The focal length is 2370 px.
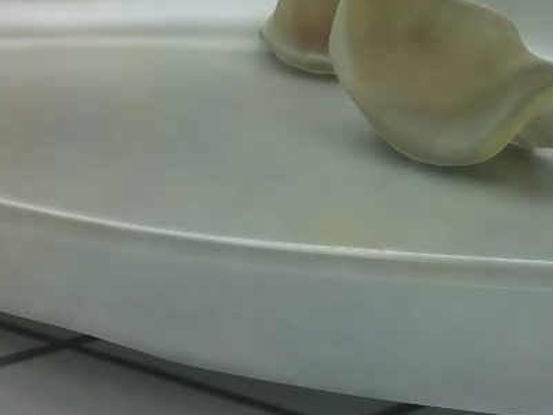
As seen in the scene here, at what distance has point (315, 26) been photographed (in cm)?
43.9

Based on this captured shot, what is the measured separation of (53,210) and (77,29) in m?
0.198

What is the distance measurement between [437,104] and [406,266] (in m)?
0.139

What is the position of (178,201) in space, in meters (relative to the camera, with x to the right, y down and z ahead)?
(-0.013, -0.001, 0.326)

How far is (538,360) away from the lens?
232 mm

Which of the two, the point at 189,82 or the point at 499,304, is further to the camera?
the point at 189,82

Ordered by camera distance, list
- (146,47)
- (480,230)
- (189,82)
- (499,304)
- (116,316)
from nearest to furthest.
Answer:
1. (499,304)
2. (116,316)
3. (480,230)
4. (189,82)
5. (146,47)

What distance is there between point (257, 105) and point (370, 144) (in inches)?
1.23

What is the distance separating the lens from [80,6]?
0.451 m

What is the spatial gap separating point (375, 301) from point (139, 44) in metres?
0.221

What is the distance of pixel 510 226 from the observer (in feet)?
1.082

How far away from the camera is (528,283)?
0.722 ft

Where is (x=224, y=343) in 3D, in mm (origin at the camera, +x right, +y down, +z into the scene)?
(-6, 14, 252)

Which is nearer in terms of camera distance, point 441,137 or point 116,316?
point 116,316

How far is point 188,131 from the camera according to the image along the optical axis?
372 millimetres

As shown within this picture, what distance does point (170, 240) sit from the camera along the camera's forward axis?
240 millimetres

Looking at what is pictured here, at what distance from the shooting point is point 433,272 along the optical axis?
224 millimetres

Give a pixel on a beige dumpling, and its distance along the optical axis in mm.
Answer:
(486, 91), 358 mm
